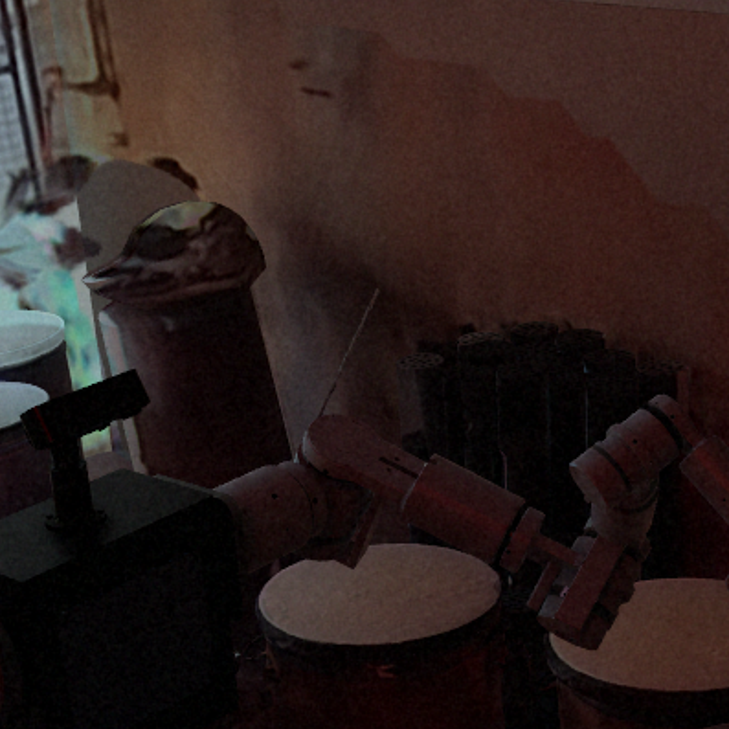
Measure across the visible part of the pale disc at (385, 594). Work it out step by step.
Physical size: about 38.5 cm
Endpoints: (260, 594), (499, 594)
Apparent size = 499 - 260 = 239 px
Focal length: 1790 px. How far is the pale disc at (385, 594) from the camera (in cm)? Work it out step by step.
Depth = focal length * physical size / apparent size = 1790 * 38.5 / 239 = 288.3 cm
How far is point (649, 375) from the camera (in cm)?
313.7
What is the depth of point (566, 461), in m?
3.142
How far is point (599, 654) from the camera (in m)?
2.595
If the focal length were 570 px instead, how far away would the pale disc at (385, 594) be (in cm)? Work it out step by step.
Depth = focal length * physical size / apparent size = 570 * 38.5 / 239 = 91.8 cm
